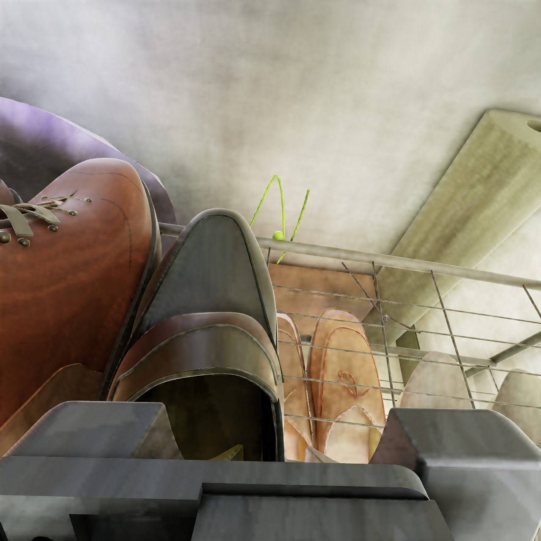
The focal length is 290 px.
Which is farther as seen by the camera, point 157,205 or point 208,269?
point 157,205

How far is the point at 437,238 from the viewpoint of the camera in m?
0.50

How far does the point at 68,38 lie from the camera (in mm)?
382

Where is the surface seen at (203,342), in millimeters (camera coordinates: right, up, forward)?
(-29, -31, 124)

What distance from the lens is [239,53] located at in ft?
1.25

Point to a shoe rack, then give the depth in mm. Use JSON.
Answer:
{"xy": [376, 260], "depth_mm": 309}

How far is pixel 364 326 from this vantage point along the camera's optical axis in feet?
2.53

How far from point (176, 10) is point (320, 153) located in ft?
0.88

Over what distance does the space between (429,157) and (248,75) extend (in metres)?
0.32

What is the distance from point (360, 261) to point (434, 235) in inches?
10.92

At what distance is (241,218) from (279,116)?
0.877 feet

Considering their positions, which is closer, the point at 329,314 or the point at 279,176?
the point at 329,314

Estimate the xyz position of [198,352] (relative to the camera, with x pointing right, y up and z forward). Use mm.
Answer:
(-30, -34, 118)

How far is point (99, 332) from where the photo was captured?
173 mm

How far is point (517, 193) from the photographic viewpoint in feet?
1.30

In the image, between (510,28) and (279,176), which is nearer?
(510,28)

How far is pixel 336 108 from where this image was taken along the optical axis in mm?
427

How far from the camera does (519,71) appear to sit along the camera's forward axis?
0.38m
